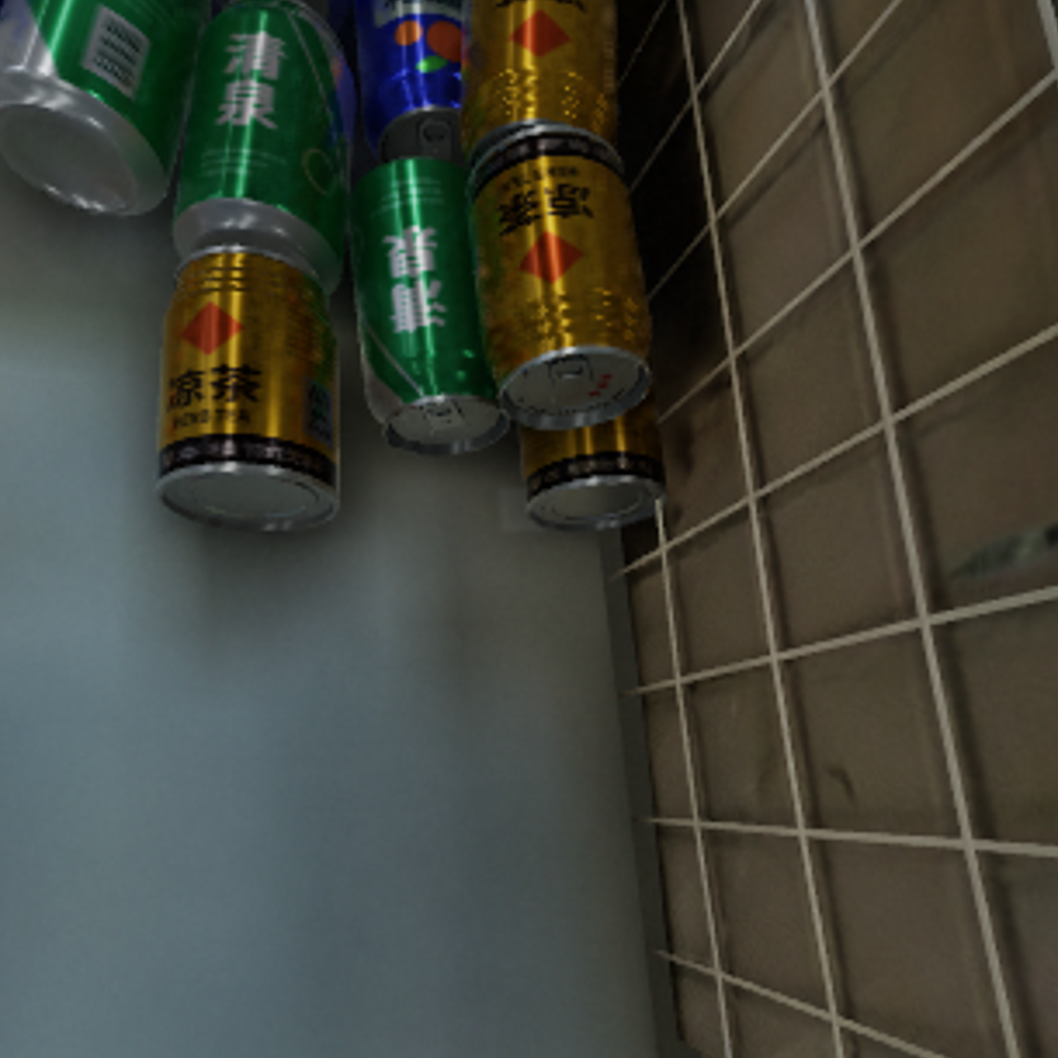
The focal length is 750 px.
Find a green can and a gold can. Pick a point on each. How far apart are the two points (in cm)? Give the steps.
Green can: pixel (88, 126), depth ≈ 27.1 cm
Gold can: pixel (556, 241), depth ≈ 26.2 cm
Offset across the image ≈ 17.6 cm
Depth offset = 27.1 - 26.2 = 0.9 cm
Straight-line distance = sqrt(offset across the image^2 + depth offset^2) = sqrt(17.6^2 + 0.9^2) = 17.6 cm
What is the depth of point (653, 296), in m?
0.369
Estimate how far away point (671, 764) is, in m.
0.357
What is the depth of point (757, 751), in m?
0.298
